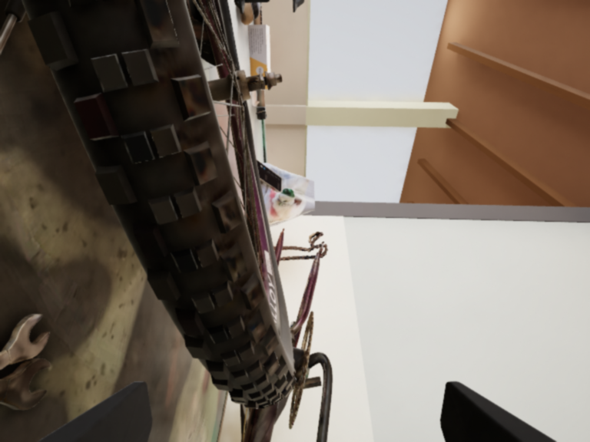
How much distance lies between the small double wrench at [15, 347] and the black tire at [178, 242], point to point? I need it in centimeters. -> Around 20.6 centimeters.
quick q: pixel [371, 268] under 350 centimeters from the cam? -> Yes
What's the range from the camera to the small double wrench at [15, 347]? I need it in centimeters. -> Maybe 22.7 centimeters.
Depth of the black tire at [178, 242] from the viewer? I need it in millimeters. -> 110 millimeters, roughly.
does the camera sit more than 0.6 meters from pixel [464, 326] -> Yes
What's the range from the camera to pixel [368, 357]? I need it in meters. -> Close to 1.242 meters.
